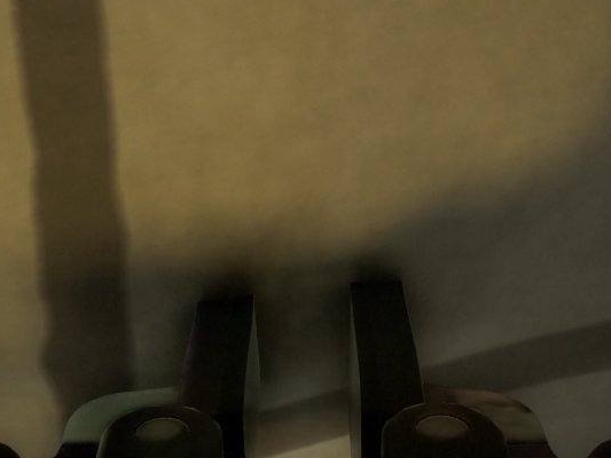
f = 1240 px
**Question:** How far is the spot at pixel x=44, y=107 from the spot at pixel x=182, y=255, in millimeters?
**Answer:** About 25 mm.

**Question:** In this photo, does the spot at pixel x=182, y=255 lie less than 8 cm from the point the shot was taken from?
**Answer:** Nope

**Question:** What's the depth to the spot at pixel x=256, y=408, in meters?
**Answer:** Around 0.143 m.

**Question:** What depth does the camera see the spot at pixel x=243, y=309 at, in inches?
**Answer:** The spot at pixel x=243, y=309 sits about 6.0 in away.

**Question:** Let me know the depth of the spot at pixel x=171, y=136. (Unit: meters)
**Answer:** About 0.146 m.

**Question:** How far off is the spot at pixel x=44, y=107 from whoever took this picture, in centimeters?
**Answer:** Looks like 14.1 cm.

